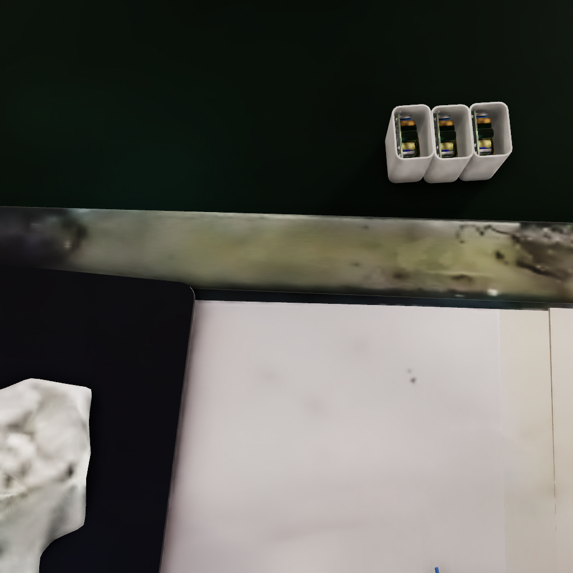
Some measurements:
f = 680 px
Q: What's the distance from my viewpoint to the filled case at (446, 154)? (Unit: millimeters)
A: That's 433 mm.
Q: What's the distance from my viewpoint to the surface at (446, 196)? (Unit: millimeters)
A: That's 473 mm.
Q: What's the distance from my viewpoint to the surface at (450, 137)? (Unit: millimeters)
A: That's 437 mm.
Q: What's the distance from my viewpoint to the surface at (351, 488)? (Unit: millimeters)
A: That's 425 mm.
